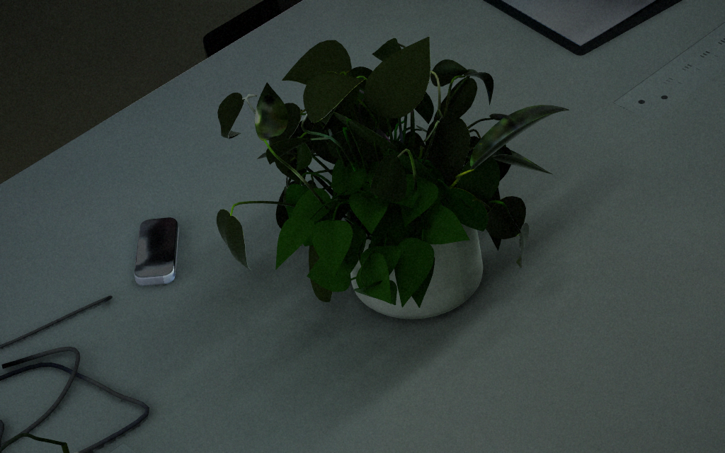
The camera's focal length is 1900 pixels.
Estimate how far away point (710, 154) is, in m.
2.64
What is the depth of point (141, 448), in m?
2.32
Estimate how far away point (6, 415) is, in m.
2.38
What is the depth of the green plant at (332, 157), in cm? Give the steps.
Actual span ≈ 39.3 cm
Endpoints: (221, 129), (525, 206)
Apparent span = √((525 − 221)² + (206 − 129)²) = 314 px
Distance from the camera = focal length × actual span / apparent span = 1900 × 39.3 / 314 = 237.8 cm
